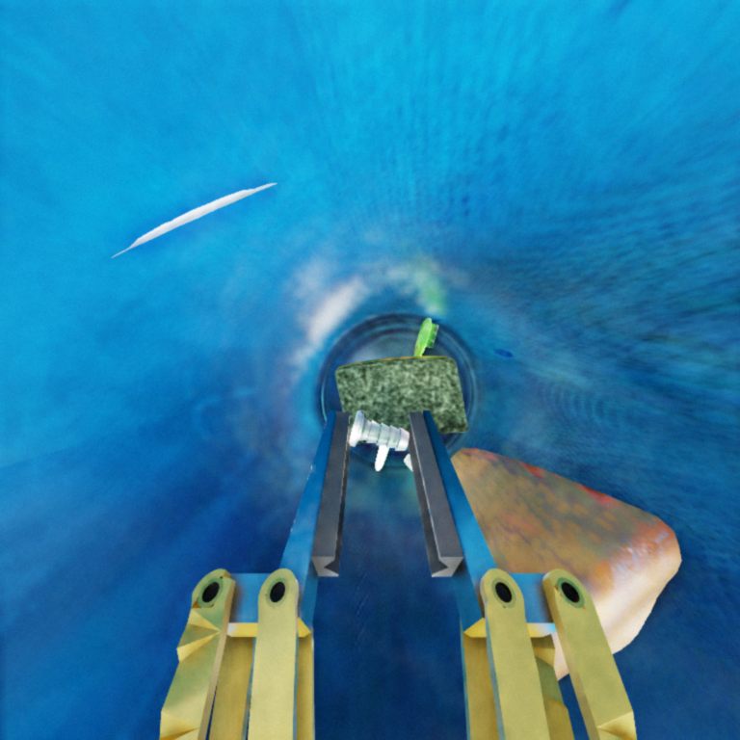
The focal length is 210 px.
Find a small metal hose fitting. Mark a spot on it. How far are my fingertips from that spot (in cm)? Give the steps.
Where the fingertips would meet: pixel (379, 426), depth ≈ 13.2 cm
Small metal hose fitting: pixel (364, 430), depth ≈ 12.7 cm
Ahead = object depth − fingertip depth = 12.7 − 13.2 = -0.5 cm
Right of the fingertips ≈ -0.9 cm
Down from the fingertips ≈ 0.3 cm
Total distance = √(ahead² + right² + down²) = √((-0.5)² + (-0.9)² + 0.3²) = 1.1 cm
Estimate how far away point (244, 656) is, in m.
0.066
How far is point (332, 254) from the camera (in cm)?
9.6
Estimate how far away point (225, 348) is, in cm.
9.6
